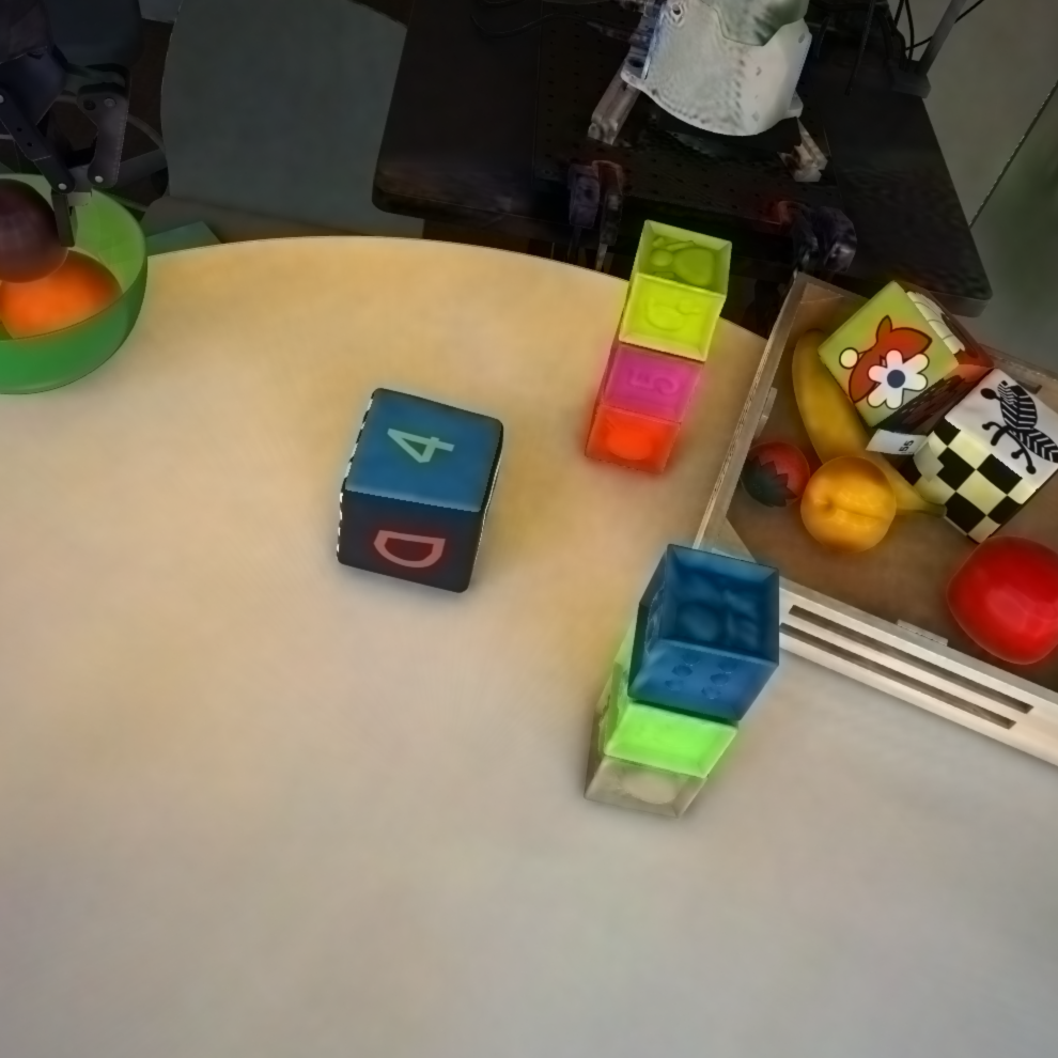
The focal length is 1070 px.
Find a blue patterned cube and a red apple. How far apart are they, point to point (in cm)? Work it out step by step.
Blue patterned cube: pixel (414, 472), depth ≈ 59.1 cm
Red apple: pixel (1043, 600), depth ≈ 63.5 cm
Difference in the image plane ≈ 37.4 cm
Depth difference = 63.5 - 59.1 = 4.4 cm
Distance = √(difference in the image plane² + depth difference²) = √(37.4² + 4.4²) = 37.7 cm
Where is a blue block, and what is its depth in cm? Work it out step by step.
Location: (712, 608)
Edge pixels: (692, 710), (725, 556)
Apparent size = √((725 - 692)² + (710 - 556)²) = 157 px
Physical size ≈ 7.4 cm
Depth = focal length × physical size / apparent size = 1070 × 7.4 / 157 = 50.4 cm
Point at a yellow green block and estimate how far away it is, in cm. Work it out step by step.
Location: (658, 298)
Edge pixels: (662, 351), (692, 230)
Apparent size = √((692 - 662)² + (351 - 230)²) = 125 px
Physical size ≈ 7.5 cm
Depth = focal length × physical size / apparent size = 1070 × 7.5 / 125 = 64.2 cm
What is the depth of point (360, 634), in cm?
61.5
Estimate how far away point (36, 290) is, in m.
0.641
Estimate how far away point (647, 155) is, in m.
1.023
